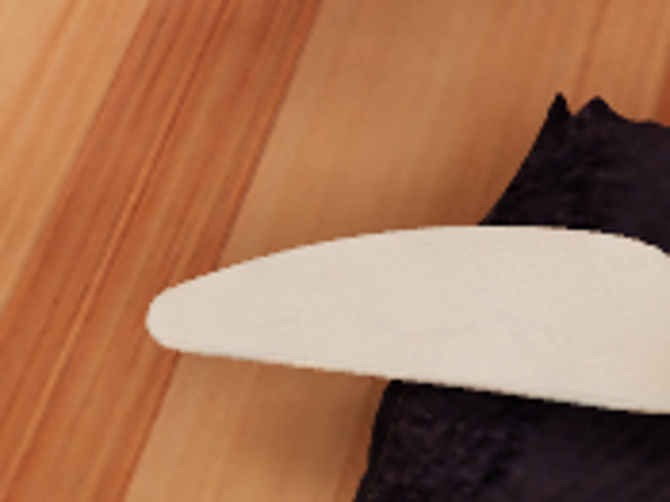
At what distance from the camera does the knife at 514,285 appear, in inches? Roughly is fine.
11
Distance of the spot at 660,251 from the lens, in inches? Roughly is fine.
11
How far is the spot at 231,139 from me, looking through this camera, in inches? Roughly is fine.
14
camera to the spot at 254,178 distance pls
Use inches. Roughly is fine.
13
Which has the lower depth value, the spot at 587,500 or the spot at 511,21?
spot at 587,500
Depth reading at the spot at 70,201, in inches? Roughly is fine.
13
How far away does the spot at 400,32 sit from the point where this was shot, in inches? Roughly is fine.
14
